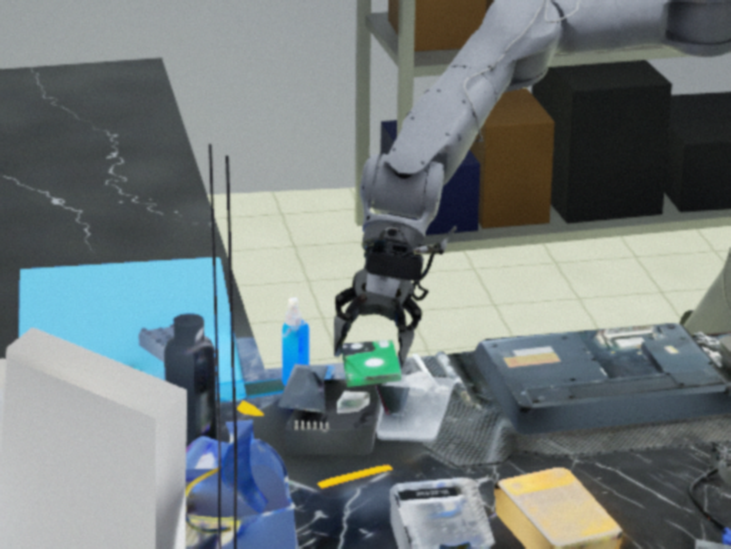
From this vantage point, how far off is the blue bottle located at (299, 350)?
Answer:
I'd say 2.9 meters.
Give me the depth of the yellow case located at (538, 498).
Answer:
It's about 2.6 meters away.
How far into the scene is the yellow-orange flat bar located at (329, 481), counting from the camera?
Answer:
Estimated at 2.7 meters.
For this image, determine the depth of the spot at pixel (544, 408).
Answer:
Estimated at 2.8 meters.
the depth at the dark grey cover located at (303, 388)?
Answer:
It's roughly 2.8 meters from the lens.
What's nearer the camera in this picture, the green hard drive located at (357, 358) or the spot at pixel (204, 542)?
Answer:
The spot at pixel (204, 542) is nearer the lens.
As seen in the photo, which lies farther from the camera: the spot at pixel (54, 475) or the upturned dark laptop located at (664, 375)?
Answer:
Looks like the upturned dark laptop located at (664, 375).
